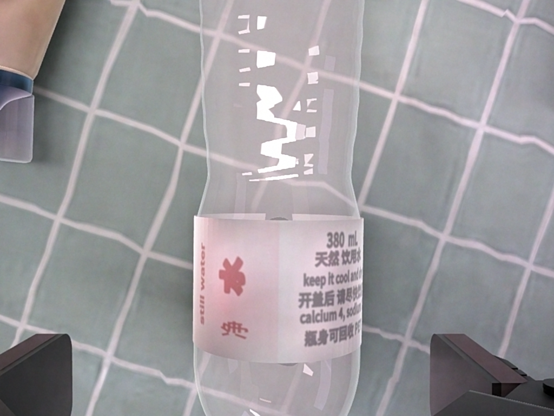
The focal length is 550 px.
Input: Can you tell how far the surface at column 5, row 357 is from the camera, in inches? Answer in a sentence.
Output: From where the picture was taken, the surface at column 5, row 357 is about 4.2 in away.
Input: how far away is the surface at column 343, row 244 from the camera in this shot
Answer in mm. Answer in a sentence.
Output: The camera is separated from the surface at column 343, row 244 by 175 mm.
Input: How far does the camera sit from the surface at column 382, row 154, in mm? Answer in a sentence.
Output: The estimated depth of the surface at column 382, row 154 from the camera is 226 mm.
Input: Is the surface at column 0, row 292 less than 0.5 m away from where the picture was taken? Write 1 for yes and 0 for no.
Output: 1
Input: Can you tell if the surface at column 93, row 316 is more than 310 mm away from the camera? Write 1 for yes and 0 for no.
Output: 0
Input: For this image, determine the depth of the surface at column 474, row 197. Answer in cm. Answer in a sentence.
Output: From the lens, the surface at column 474, row 197 is about 22.5 cm away.
